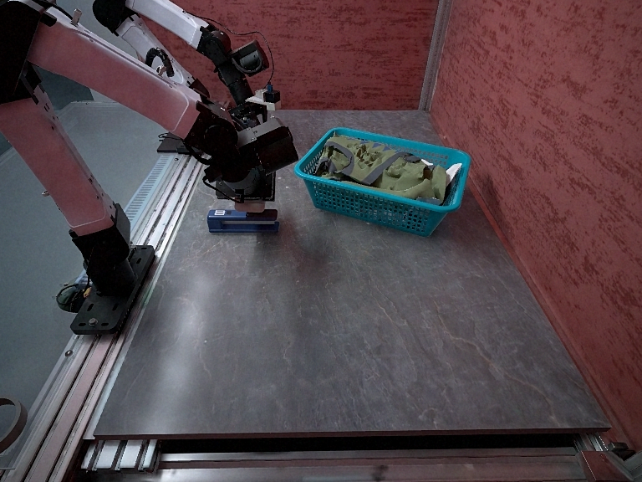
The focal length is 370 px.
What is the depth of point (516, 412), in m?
0.513
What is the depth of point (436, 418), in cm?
50.6
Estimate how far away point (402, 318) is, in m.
0.632
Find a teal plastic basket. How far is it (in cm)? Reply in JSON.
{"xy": [450, 207], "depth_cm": 69.7}
